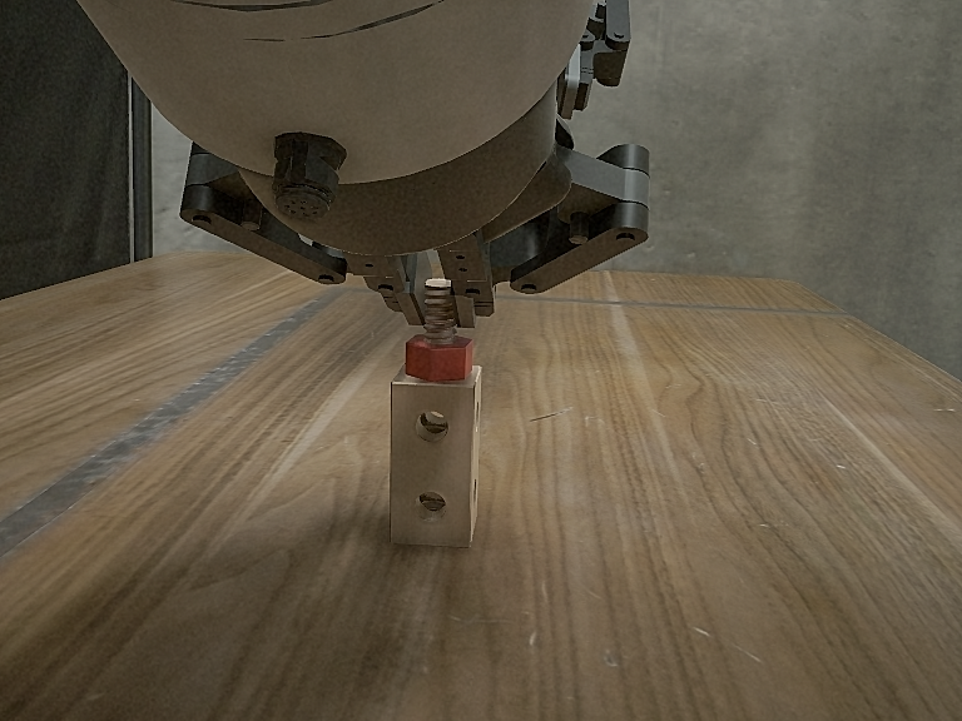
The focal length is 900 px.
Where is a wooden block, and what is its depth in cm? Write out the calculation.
Location: (421, 468)
Edge pixels: (431, 545), (436, 381)
Span in the image = sqrt((436 - 431)^2 + (545 - 381)^2) = 164 px
Actual span: about 6.2 cm
Depth = focal length * actual span / span in the image = 900 * 6.2 / 164 = 34.0 cm
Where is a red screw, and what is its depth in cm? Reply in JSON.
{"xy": [441, 363], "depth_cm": 31.4}
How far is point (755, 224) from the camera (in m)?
1.046
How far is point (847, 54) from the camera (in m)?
0.993
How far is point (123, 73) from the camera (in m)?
1.030
